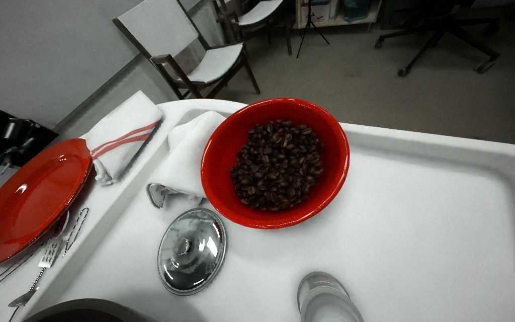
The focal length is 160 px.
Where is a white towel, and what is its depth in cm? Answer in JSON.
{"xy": [106, 145], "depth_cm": 27.5}
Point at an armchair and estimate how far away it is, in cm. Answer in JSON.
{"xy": [174, 29], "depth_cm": 112.7}
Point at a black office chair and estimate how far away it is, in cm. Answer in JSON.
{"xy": [406, 70], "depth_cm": 109.3}
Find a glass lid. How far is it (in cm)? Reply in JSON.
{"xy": [187, 257], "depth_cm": 17.8}
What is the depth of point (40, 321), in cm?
14.2
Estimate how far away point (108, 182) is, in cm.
28.7
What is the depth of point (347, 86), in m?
1.228
